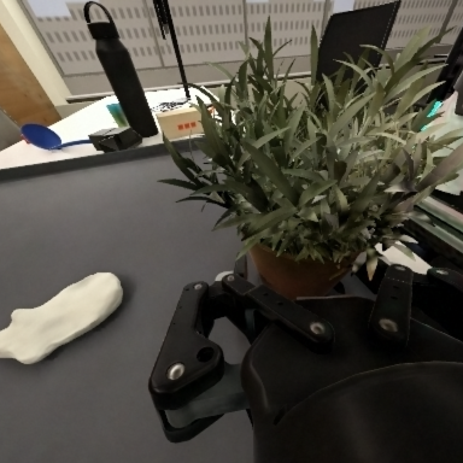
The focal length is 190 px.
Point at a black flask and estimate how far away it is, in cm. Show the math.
Location: (135, 106)
Opposite edges: (114, 91), (139, 80)
Apparent span = sqrt((139 - 114)**2 + (91 - 80)**2) = 27 px
Physical span ~ 7.2 cm
Depth = focal length * physical span / apparent span = 190 * 7.2 / 27 = 50.7 cm
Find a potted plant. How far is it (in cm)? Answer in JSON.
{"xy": [326, 210], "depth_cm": 7.0}
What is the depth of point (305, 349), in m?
0.068
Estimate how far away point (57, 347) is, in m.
0.144
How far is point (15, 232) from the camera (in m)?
0.253
